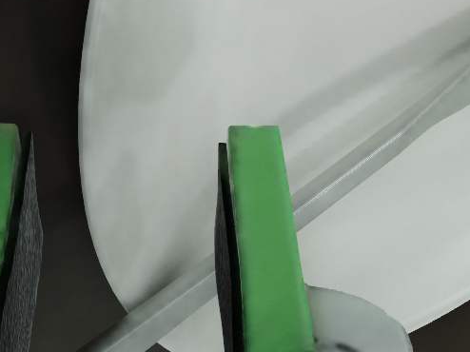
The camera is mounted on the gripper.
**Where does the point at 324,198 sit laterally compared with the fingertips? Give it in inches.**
right 1.5 inches

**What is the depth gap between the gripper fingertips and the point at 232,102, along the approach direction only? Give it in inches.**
1.3 inches

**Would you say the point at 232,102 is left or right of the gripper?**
right

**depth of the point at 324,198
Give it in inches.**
6.8 inches

